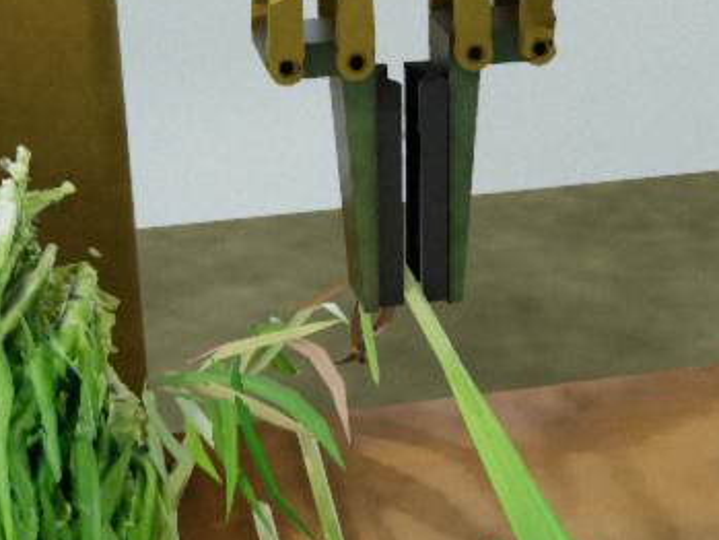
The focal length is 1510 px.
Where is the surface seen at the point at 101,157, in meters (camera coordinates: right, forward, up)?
(-0.130, 0.782, 0.057)

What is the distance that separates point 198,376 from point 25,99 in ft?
1.009

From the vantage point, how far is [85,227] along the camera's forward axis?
796mm

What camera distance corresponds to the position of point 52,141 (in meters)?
0.773

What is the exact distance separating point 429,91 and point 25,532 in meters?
0.153

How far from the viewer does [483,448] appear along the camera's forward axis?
0.366 metres

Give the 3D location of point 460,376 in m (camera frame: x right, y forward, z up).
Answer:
(0.026, 0.393, -0.027)

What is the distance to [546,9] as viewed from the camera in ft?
1.332

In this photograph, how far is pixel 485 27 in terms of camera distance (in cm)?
40.2

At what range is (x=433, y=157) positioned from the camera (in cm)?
42.2

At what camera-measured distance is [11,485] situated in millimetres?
379

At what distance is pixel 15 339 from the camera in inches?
17.67

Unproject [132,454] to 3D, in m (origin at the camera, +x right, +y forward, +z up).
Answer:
(-0.066, 0.462, -0.054)

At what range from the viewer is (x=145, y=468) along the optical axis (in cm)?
45.5
